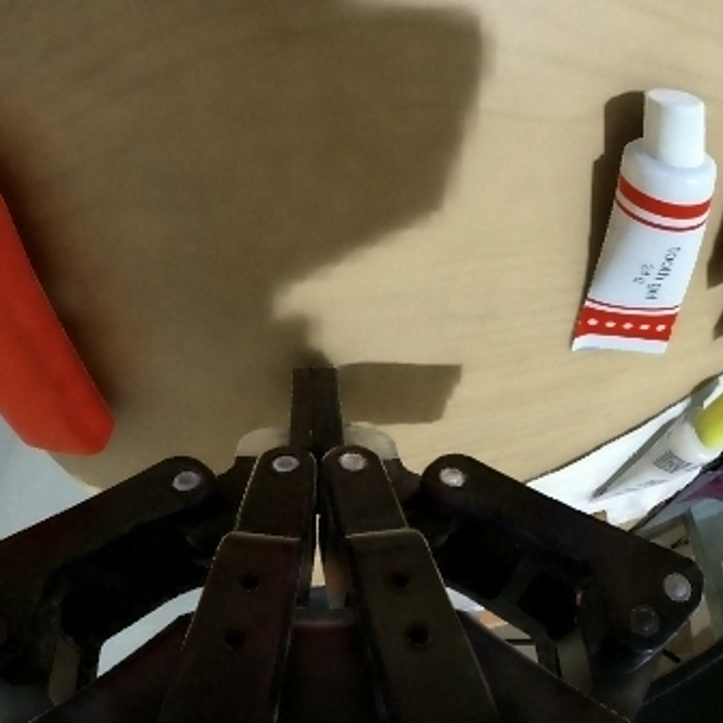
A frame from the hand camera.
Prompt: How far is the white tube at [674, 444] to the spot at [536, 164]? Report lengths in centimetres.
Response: 18.3 centimetres.

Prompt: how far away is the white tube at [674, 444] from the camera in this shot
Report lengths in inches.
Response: 6.9 inches.

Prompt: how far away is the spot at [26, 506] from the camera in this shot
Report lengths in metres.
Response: 0.712 metres.

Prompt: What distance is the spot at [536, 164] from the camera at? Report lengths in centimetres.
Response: 8.0 centimetres.

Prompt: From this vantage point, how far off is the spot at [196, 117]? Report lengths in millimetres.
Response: 65 millimetres.

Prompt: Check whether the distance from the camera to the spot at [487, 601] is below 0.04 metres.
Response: Nope.

